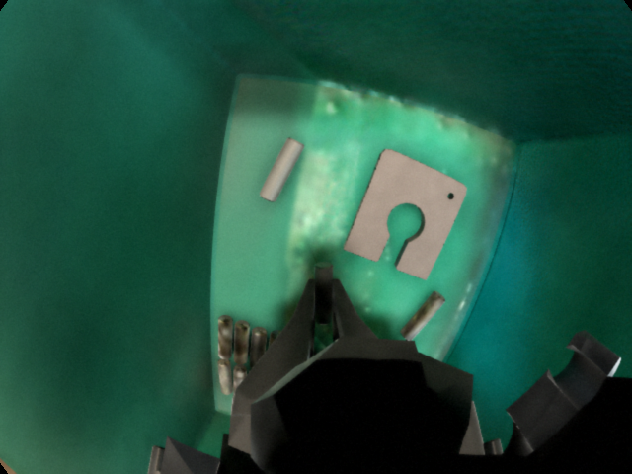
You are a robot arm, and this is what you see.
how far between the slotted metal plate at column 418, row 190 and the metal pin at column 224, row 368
Around 16.8 cm
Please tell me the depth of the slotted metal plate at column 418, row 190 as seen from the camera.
Around 12.5 cm
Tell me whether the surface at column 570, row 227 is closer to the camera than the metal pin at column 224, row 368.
Yes
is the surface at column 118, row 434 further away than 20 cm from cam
No
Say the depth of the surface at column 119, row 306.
Around 7.5 cm
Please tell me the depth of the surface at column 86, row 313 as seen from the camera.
Around 5.8 cm
